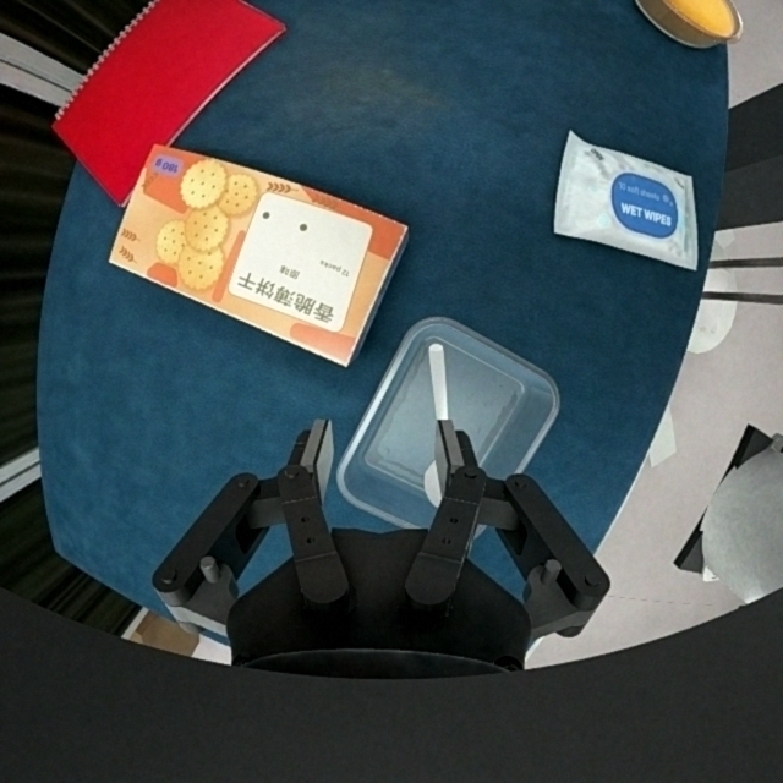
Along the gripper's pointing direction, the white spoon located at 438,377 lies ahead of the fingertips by 10 cm.
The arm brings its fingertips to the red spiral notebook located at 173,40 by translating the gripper 19 cm to the left, 29 cm up and 19 cm forward.
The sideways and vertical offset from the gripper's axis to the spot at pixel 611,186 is 17 cm to the right and 13 cm up.
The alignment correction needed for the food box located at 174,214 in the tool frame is 14 cm to the left and 11 cm up.
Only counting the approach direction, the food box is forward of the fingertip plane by 10 cm.
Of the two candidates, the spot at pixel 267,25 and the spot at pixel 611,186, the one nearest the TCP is the spot at pixel 611,186.
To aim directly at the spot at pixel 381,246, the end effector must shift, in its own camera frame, up.
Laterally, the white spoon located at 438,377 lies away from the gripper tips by 4 cm to the right.
